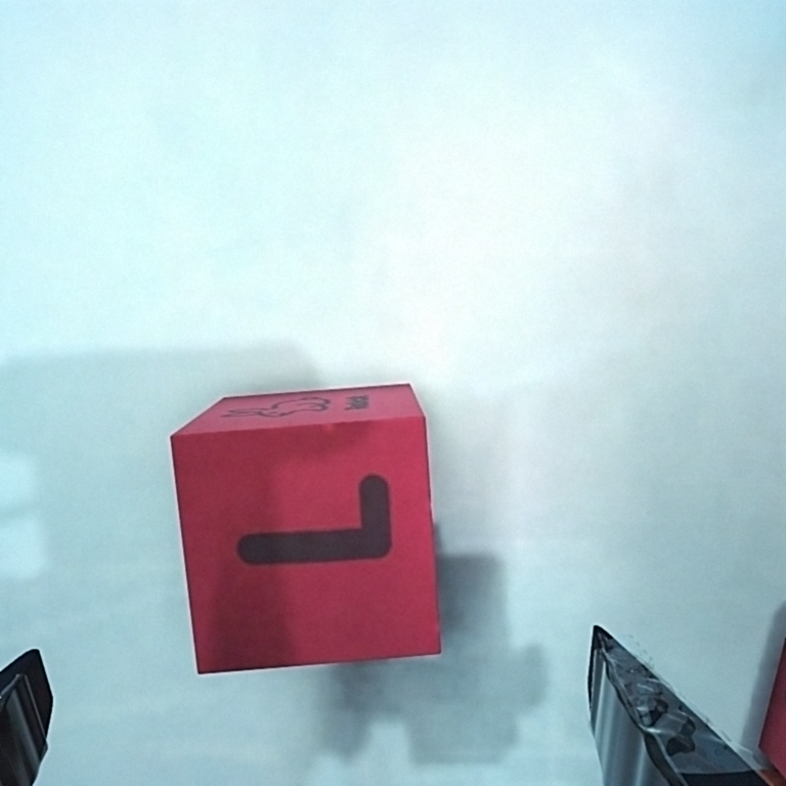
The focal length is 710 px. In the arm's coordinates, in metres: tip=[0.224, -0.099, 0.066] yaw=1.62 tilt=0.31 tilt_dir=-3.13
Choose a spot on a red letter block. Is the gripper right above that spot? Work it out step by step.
Red letter block: pixel (338, 543)
Going straight down, the gripper lands at: (331, 574)
Offset right in the image ≈ 0.001 m
Offset up in the image ≈ 0.006 m
Image right, in the arm's axes = (cos(yaw), sin(yaw)) = (cos(1.62), sin(1.62)) = (-0.049, 0.999)
Image up, in the arm's axes = (-sin(yaw), cos(yaw)) = (-0.999, -0.049)
Move = offset right × image right + offset up × image up = 0.001 × (-0.049, 0.999) + 0.006 × (-0.999, -0.049) = (-0.006, 0.001) m
Target = tip + move = (0.224, -0.099) + (-0.006, 0.001) = (0.218, -0.098) m
Length of the move = √((-0.006)² + 0.001²) = 0.006 m
Lined up (within 0.02 m)? 0.006 < 0.02, so yes
